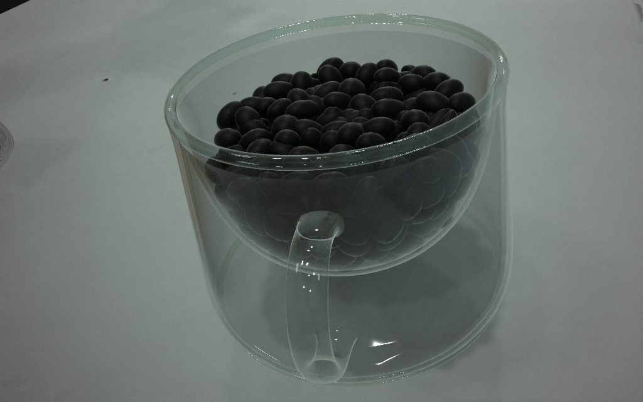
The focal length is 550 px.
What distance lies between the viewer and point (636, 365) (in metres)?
0.145

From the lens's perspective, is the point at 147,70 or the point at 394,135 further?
the point at 147,70

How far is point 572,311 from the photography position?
16.2 centimetres

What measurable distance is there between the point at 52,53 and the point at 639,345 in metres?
0.441

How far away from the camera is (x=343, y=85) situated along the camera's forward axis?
0.534 feet

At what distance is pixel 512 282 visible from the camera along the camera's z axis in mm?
174

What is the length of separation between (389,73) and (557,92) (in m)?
0.144

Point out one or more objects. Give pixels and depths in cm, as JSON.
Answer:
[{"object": "coffee beans", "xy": [374, 72], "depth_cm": 17.0}, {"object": "clear coffee cup", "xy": [387, 245], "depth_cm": 12.2}]

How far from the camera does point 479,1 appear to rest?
0.397 meters

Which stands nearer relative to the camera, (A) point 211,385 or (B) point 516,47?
(A) point 211,385

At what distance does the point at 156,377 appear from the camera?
162 mm

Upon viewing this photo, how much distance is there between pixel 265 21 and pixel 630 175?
0.300 m

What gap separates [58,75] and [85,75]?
0.075 feet

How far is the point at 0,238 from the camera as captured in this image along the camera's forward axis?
23.3 centimetres

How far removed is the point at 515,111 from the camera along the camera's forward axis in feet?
0.858

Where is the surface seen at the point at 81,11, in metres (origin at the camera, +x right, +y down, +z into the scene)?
(-0.232, -0.183, 0.528)

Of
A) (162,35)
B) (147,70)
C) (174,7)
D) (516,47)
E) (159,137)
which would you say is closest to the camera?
(159,137)

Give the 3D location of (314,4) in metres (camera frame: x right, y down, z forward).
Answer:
(-0.005, -0.160, 0.445)
